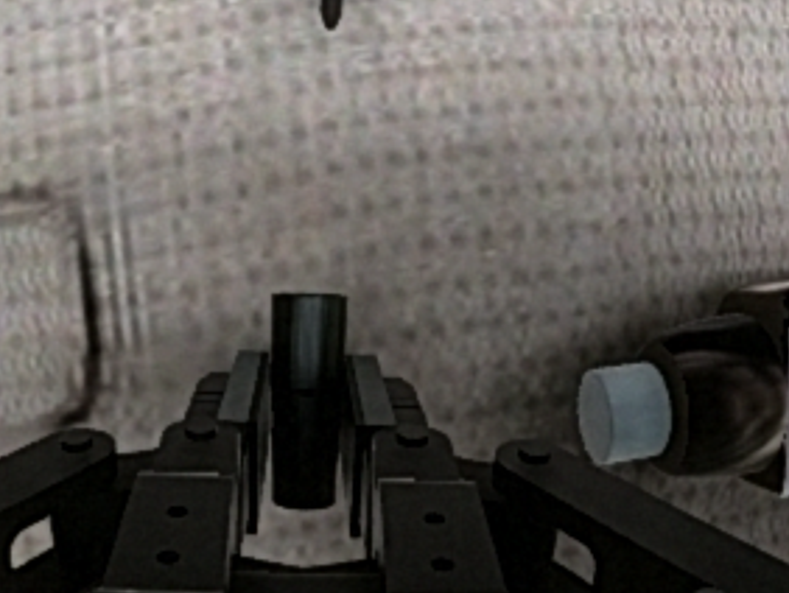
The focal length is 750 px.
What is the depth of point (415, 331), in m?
0.193
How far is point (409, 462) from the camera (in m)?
0.105
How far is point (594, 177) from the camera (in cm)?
19.4
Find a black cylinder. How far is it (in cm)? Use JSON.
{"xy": [297, 429], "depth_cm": 14.6}
